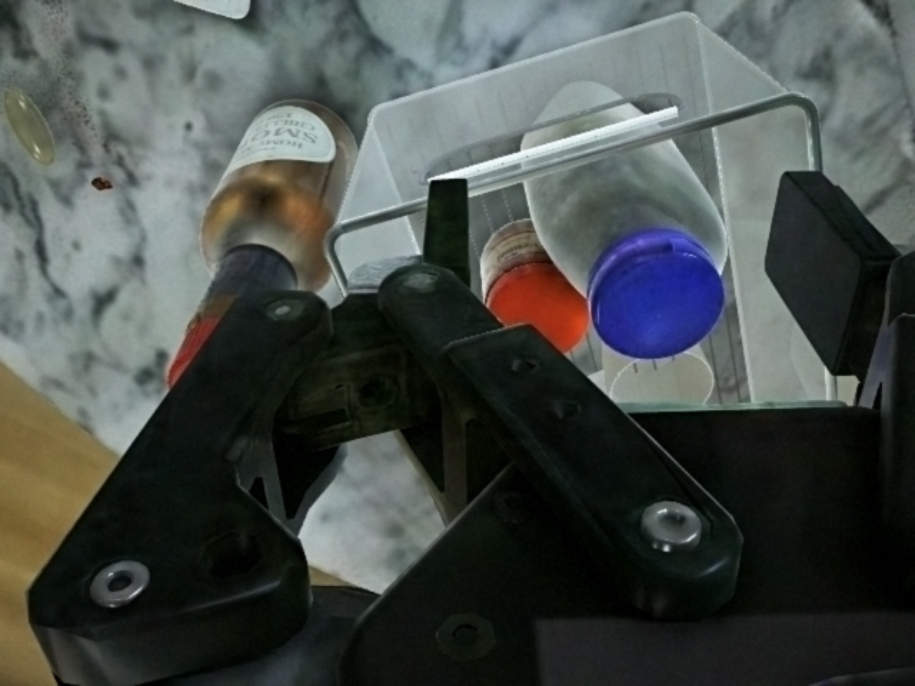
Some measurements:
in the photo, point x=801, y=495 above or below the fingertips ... below
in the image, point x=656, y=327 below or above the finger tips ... below
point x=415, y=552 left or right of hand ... left
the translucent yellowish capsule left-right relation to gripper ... left
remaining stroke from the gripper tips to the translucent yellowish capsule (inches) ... 8
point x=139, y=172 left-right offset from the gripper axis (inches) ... left: 7
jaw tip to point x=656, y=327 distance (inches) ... 4
